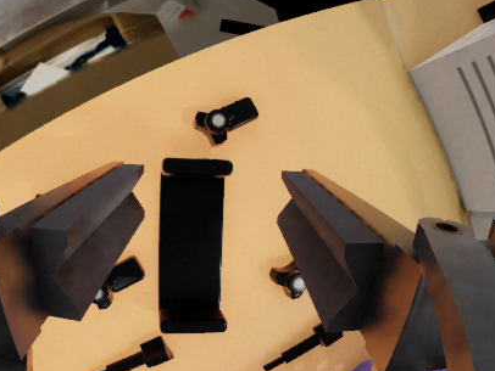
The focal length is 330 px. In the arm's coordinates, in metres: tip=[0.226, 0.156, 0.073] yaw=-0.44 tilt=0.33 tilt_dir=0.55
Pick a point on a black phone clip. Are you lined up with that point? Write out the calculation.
Black phone clip: at (185, 237)
Spot straight below the gripper: (199, 192)
Offset right in the picture ≈ -0.005 m
Offset up in the picture ≈ -0.021 m
Picture right, in the arm's axes = (cos(yaw), sin(yaw)) = (cos(-0.44), sin(-0.44)) = (0.905, -0.426)
Picture up, in the arm's axes = (-sin(yaw), cos(yaw)) = (0.426, 0.905)
Move = offset right × picture right + offset up × picture up = -0.005 × (0.905, -0.426) + (-0.021) × (0.426, 0.905) = (-0.013, -0.017) m
Target = tip + move = (0.226, 0.156) + (-0.013, -0.017) = (0.213, 0.139) m
Distance to move = √((-0.013)² + (-0.017)²) = 0.021 m
Lined up (within 0.02 m)? 0.021 ≥ 0.02, so no
